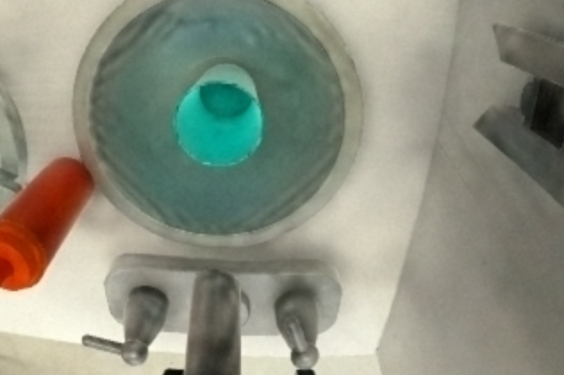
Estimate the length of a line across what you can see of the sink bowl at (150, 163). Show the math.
True size ≈ 16.2 cm
Edges: (71, 108), (363, 108)
Size in pixels = 363 - 71 = 292 px
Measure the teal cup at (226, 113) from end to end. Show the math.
True size ≈ 5.6 cm
Edges: (187, 153), (255, 85)
Size in pixels = √((255 - 187)² + (153 - 85)²) = 96 px
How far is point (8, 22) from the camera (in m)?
0.203
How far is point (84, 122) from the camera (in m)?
0.228
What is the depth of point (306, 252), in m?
0.275
